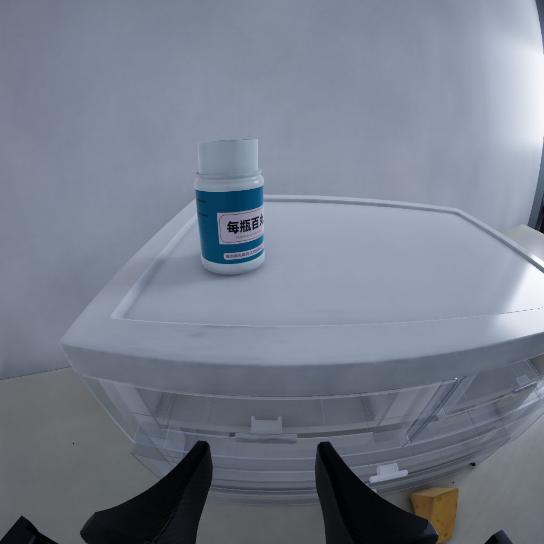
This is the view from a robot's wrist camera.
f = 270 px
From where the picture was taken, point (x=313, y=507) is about 191 millimeters away.
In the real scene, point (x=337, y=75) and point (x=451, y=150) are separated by 414 millimeters, point to point.
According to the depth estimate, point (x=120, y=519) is 42 millimeters from the camera.
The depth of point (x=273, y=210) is 251 millimeters.
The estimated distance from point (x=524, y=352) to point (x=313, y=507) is 239 millimeters.
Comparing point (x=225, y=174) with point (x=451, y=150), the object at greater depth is point (x=451, y=150).
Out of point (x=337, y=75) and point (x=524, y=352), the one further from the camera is point (x=337, y=75).
